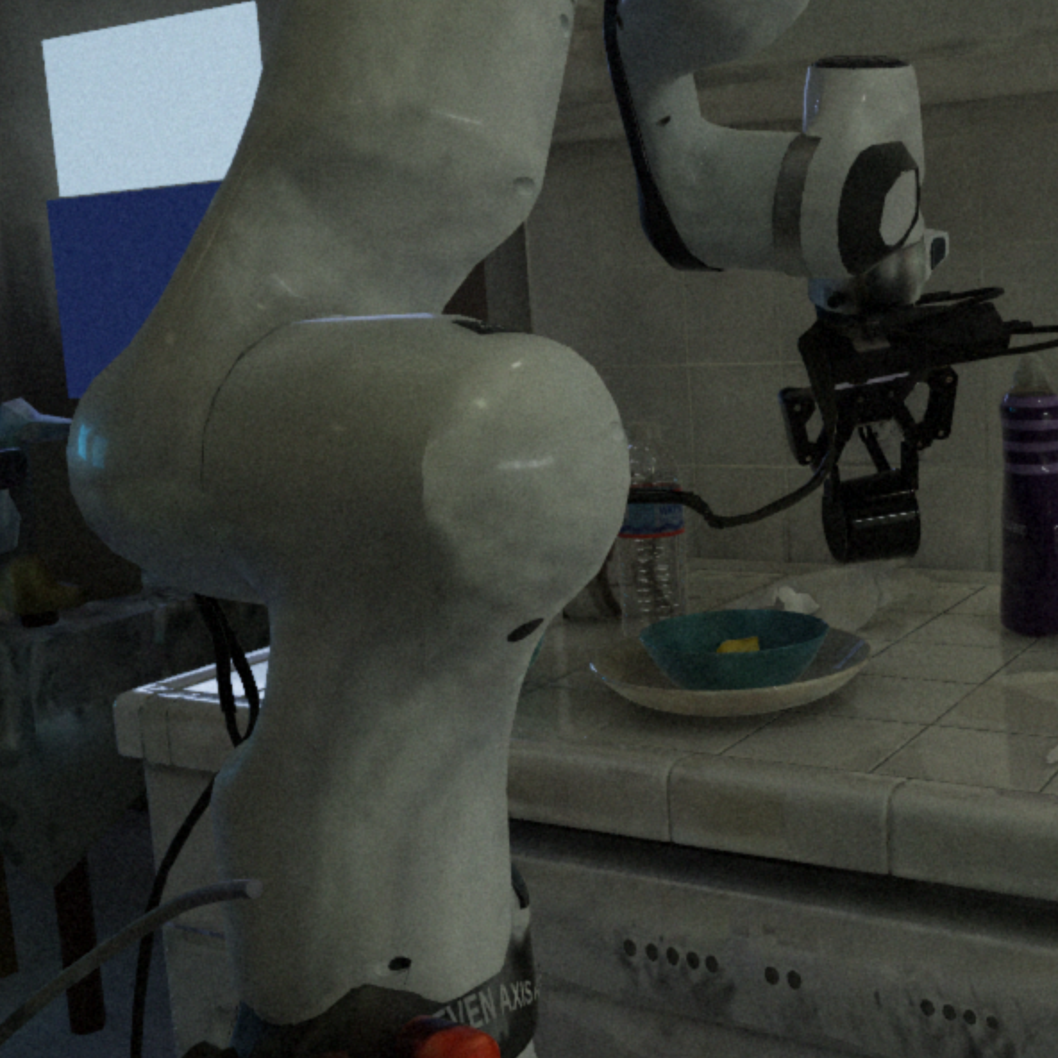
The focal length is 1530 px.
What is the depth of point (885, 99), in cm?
103.8
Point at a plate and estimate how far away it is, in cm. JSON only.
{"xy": [846, 654], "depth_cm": 120.6}
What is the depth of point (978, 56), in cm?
118.1
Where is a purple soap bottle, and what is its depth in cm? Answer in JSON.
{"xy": [1039, 415], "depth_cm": 127.8}
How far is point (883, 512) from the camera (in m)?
1.231
